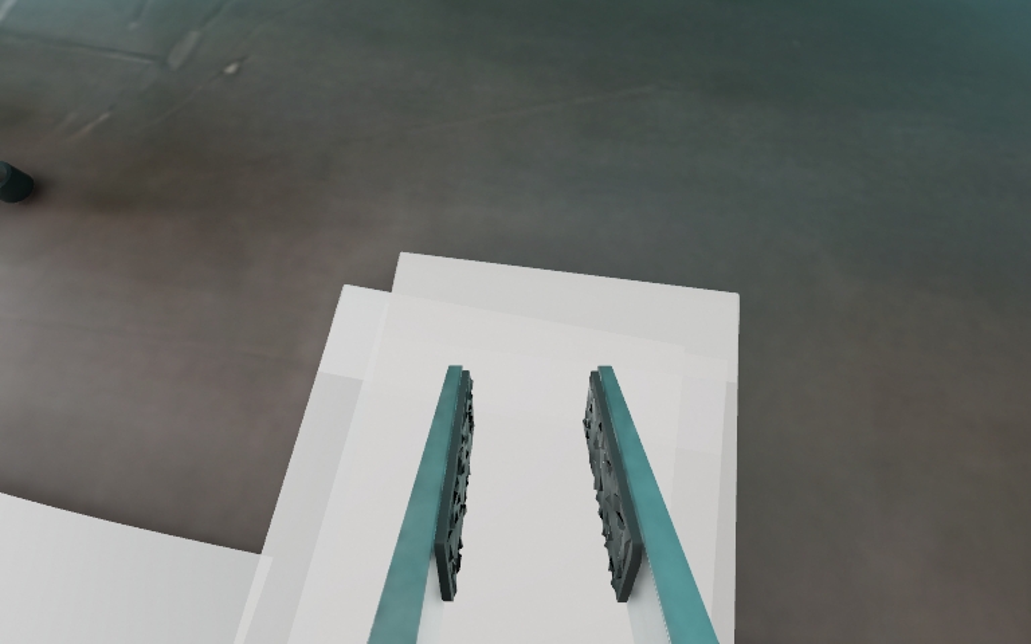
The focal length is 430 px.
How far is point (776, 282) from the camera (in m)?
0.18
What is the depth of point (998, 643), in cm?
14.7
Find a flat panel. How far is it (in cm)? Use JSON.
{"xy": [290, 554], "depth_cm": 15.1}
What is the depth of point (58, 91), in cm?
21.1
